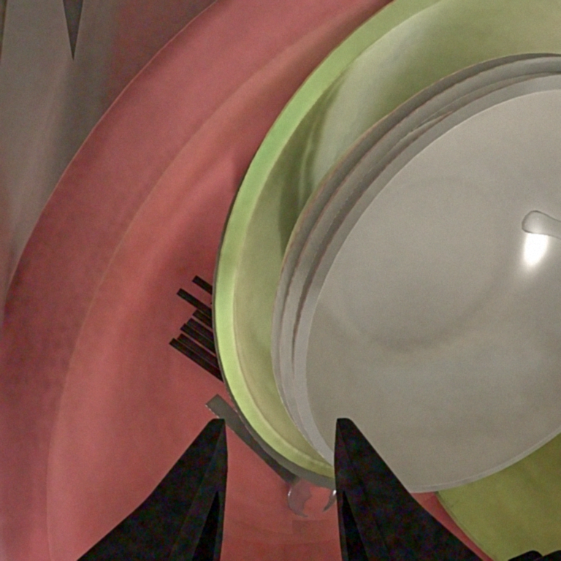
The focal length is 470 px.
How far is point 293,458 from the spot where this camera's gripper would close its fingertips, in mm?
88

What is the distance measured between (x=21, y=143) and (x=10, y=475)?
0.252 feet

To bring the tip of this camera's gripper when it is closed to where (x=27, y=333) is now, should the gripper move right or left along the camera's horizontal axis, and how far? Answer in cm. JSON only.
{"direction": "left", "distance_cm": 5.7}

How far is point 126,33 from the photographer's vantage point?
0.197 meters

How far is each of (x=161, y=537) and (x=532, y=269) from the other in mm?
201

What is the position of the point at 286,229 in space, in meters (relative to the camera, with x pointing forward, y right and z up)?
(0.183, 0.002, 0.020)

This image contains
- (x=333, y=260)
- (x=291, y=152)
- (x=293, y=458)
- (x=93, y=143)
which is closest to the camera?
(x=93, y=143)

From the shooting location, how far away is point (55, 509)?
12.6 cm

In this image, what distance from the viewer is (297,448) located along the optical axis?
187mm

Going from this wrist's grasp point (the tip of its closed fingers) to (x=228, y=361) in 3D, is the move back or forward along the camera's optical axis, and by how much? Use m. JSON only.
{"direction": "forward", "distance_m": 0.049}

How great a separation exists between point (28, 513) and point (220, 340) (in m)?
0.068

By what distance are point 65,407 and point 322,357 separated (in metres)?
0.097

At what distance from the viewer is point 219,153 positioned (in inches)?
6.68

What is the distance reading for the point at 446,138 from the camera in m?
0.166

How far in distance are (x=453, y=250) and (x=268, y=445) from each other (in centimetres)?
11.3

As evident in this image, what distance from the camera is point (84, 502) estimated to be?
0.148 metres

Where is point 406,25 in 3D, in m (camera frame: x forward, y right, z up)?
(0.141, 0.038, 0.077)

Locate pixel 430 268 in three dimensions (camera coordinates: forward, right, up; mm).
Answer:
(202, 65, 5)

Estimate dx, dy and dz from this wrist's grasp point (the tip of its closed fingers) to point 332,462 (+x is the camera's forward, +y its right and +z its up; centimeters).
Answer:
(5.1, 1.8, -2.5)

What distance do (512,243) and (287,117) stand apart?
5.17 inches

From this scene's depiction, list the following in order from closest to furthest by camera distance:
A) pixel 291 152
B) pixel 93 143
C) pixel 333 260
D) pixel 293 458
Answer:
1. pixel 93 143
2. pixel 333 260
3. pixel 291 152
4. pixel 293 458

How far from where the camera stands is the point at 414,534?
0.063m

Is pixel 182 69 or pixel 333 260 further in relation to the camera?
pixel 333 260

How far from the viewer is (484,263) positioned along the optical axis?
21.0cm

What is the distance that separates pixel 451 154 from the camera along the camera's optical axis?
0.176m

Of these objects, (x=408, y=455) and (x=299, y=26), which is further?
(x=408, y=455)

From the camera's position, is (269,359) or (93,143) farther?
(269,359)
